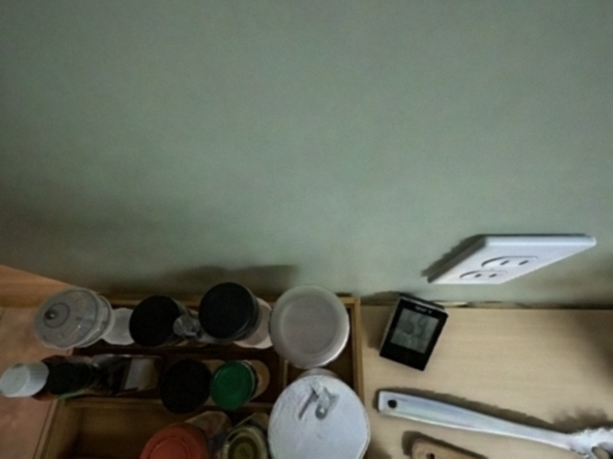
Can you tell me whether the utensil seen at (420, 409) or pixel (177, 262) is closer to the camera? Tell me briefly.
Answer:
I'd say pixel (177, 262).
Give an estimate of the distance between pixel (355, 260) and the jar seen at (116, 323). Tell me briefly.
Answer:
Roughly 31.1 cm in a straight line.
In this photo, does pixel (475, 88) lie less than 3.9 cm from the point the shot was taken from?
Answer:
No
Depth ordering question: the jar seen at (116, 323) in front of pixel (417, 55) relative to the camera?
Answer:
No
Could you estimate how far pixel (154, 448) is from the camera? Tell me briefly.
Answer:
Estimated at 26.8 cm.
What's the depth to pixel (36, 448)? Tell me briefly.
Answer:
Approximately 115.7 cm.
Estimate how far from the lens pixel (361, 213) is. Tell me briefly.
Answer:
It's roughly 17.8 cm from the lens.
